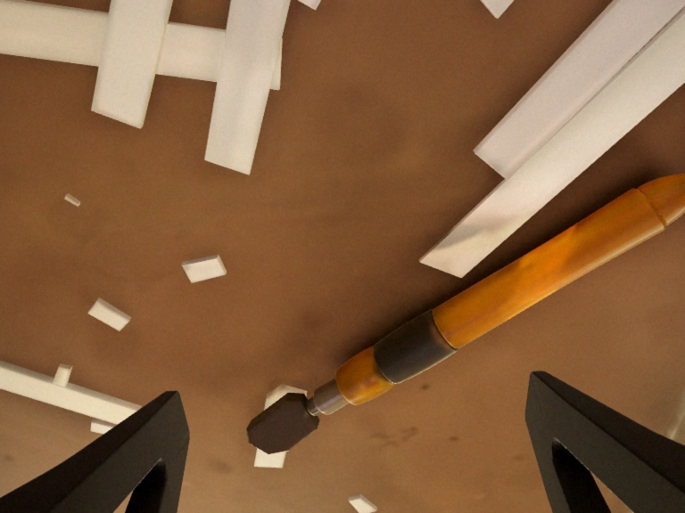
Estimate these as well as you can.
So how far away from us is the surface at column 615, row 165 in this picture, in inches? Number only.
5.4
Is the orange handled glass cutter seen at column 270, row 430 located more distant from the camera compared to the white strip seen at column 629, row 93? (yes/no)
yes
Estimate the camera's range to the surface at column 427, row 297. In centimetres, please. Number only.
16.5
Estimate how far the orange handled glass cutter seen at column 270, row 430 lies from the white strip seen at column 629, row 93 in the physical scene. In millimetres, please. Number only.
151
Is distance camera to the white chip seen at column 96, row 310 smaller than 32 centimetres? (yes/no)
yes
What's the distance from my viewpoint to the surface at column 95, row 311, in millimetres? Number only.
167
